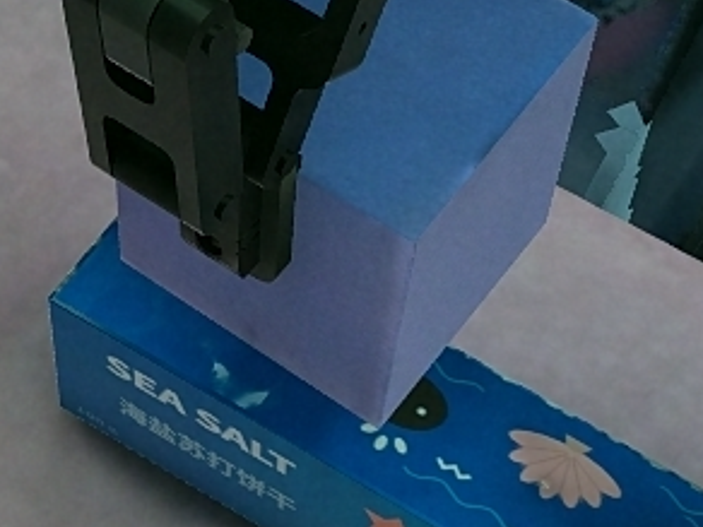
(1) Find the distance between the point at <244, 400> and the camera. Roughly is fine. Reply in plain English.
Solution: It's about 18 inches away.
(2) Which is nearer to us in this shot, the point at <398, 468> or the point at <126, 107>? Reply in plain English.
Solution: The nearer one is the point at <126, 107>.
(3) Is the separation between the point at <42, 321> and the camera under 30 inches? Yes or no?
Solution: yes
